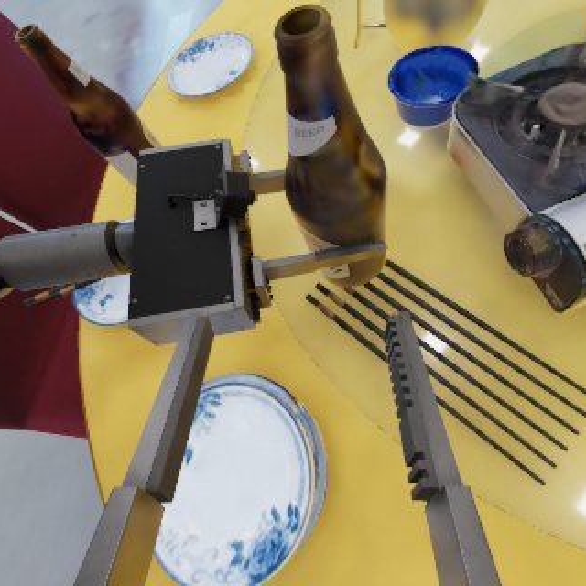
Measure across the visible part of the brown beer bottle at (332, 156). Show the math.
Actual size ≈ 13.7 cm
Endpoints: (316, 5), (342, 246)
Size in pixels = √((342 - 316)² + (246 - 5)²) = 242 px
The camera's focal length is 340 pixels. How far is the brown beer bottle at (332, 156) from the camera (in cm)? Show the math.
Depth = focal length · actual size / size in pixels = 340 · 13.7 / 242 = 19.2 cm
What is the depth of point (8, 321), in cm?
73.7
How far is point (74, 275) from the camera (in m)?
0.260
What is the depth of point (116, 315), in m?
0.440
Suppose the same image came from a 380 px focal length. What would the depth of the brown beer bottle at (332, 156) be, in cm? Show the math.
Depth = focal length · actual size / size in pixels = 380 · 13.7 / 242 = 21.5 cm
